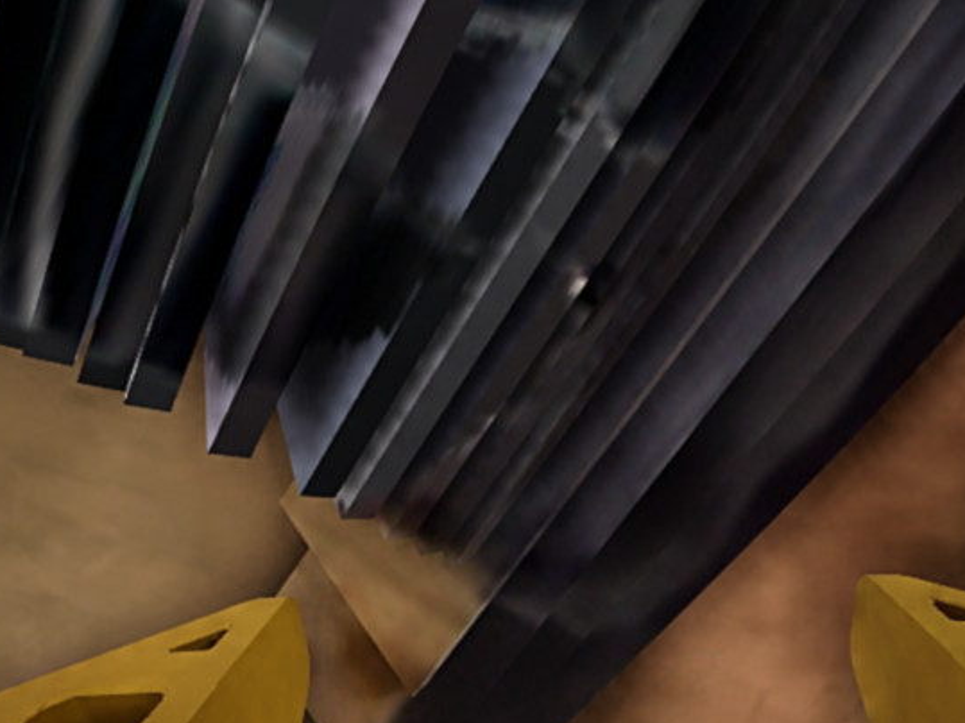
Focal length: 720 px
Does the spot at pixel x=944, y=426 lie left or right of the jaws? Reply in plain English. Aligning the TCP with the spot at pixel x=944, y=426 requires a shift to the right.
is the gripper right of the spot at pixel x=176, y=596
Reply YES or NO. YES
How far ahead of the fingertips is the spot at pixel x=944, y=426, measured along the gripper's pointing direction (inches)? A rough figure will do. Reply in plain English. For the fingertips to be even with the spot at pixel x=944, y=426, the arm must advance 1 inch.
